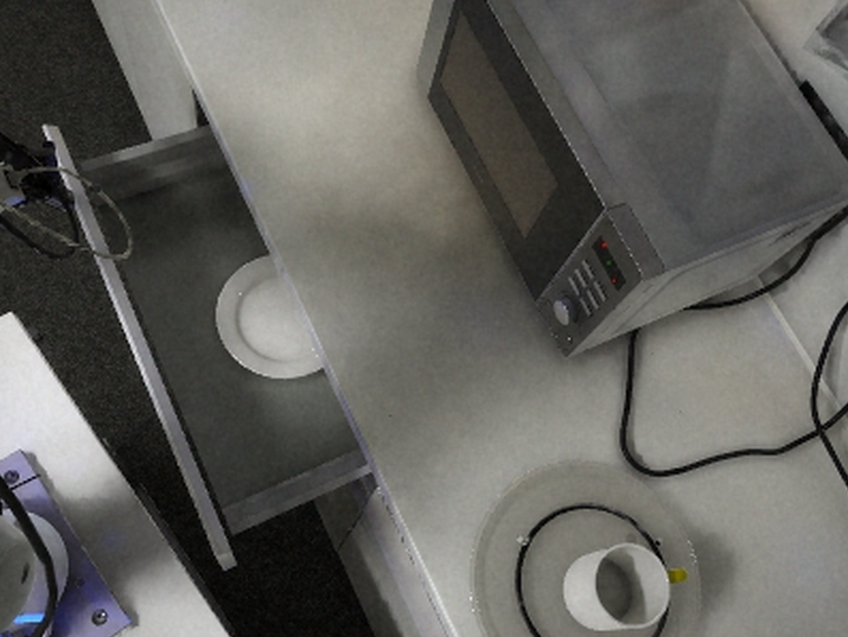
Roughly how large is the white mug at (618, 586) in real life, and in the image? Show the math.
Physical size ≈ 11.4 cm
Endpoints: (563, 586), (670, 586)
Size in the image = 670 - 563 = 107 px
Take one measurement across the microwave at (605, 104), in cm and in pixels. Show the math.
Physical size ≈ 36.7 cm
Endpoints: (470, 177), (756, 25)
Size in the image = √((756 - 470)² + (177 - 25)²) = 324 px
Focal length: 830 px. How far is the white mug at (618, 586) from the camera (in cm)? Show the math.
Depth = focal length · physical size / size in the image = 830 · 11.4 / 107 = 88.4 cm
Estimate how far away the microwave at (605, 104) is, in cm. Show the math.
Depth = focal length · physical size / size in the image = 830 · 36.7 / 324 = 94.0 cm
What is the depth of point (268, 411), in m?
1.14
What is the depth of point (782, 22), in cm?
93.1
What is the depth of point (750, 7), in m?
0.96
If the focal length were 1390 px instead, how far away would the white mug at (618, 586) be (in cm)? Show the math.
Depth = focal length · physical size / size in the image = 1390 · 11.4 / 107 = 148.1 cm
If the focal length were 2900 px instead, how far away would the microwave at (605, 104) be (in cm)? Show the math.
Depth = focal length · physical size / size in the image = 2900 · 36.7 / 324 = 328.5 cm
